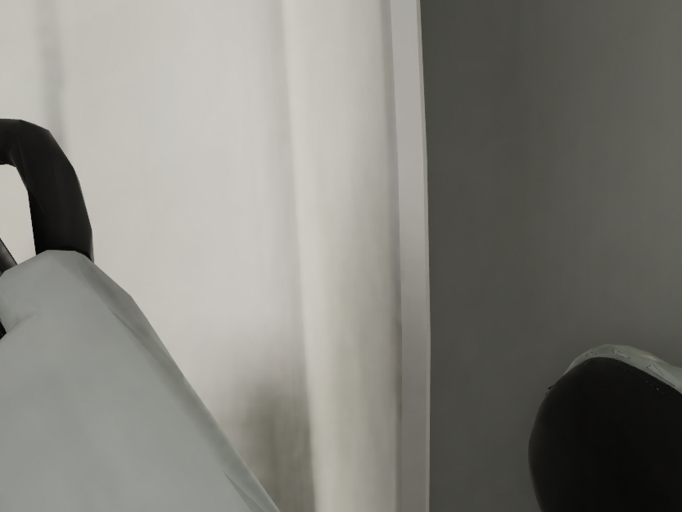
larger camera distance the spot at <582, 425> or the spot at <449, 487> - The spot at <449, 487>
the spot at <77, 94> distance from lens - 18.4 centimetres
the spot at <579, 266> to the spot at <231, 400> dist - 7.1 centimetres
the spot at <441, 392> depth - 19.2 centimetres
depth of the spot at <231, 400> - 19.0 centimetres
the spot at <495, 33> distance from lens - 18.4 centimetres
